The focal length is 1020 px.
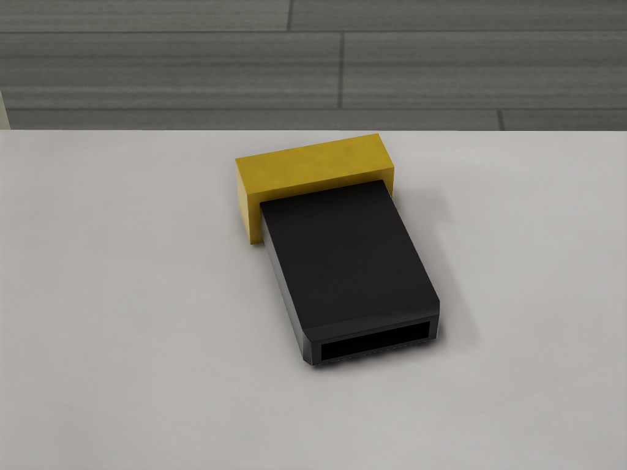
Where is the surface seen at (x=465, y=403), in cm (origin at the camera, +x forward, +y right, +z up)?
(21.9, 3.3, -3.6)

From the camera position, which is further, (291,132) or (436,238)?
(291,132)

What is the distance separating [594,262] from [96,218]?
12.9cm

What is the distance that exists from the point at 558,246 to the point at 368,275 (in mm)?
56

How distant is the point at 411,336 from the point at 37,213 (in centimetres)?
10.9

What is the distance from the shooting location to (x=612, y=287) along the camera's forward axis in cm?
24.5

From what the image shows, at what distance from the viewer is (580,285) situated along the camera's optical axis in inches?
9.70

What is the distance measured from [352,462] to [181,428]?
3.7 cm

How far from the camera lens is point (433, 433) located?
0.21m

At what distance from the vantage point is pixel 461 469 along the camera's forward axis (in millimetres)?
206

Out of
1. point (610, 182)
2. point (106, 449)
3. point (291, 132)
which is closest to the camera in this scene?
point (106, 449)

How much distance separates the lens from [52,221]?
27.1cm

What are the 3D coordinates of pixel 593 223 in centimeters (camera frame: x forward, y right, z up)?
(26.4, 7.3, 0.3)

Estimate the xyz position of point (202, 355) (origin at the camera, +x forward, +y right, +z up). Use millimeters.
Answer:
(232, -25, -28)

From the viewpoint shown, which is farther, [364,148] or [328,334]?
[364,148]

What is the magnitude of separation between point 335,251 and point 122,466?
6.9cm

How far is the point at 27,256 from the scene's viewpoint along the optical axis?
26.0cm

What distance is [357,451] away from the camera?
0.691ft

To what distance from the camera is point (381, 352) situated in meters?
0.23

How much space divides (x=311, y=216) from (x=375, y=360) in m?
0.04

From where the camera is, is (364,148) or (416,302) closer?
(416,302)

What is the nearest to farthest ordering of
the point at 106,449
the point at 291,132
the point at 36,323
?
1. the point at 106,449
2. the point at 36,323
3. the point at 291,132

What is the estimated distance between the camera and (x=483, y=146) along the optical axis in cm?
29.1
